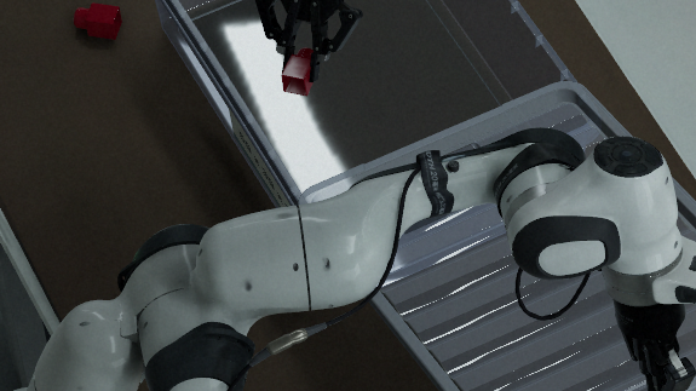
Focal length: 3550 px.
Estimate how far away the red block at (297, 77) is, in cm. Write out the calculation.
Actual size ≈ 5.1 cm
Edges: (297, 53), (297, 94)
Apparent size = 94 - 53 = 41 px
Distance = focal length · actual size / apparent size = 3550 · 5.1 / 41 = 441.6 cm
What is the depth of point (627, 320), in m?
3.756
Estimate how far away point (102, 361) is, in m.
3.691
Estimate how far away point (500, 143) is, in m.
3.748
